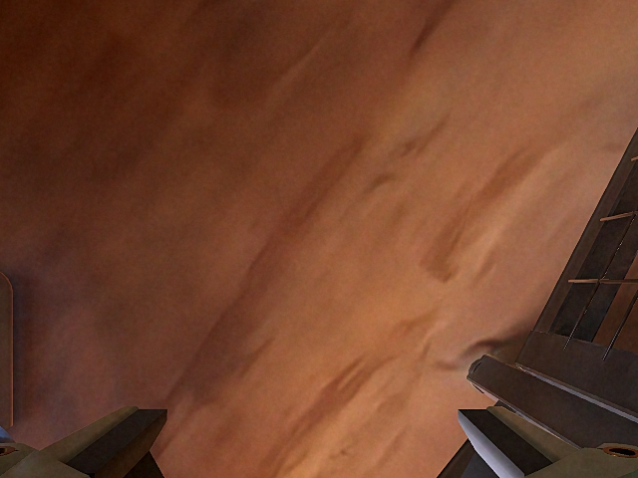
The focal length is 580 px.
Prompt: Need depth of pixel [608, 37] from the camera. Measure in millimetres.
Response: Close to 481 millimetres.

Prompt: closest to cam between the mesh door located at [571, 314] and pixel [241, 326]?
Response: The mesh door located at [571, 314] is closer.

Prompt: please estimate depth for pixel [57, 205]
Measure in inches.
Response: Somewhere near 18.3 inches.

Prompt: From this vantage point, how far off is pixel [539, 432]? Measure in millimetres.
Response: It's roughly 126 millimetres from the lens.

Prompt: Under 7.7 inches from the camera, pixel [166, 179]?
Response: nope

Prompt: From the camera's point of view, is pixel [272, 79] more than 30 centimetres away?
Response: yep

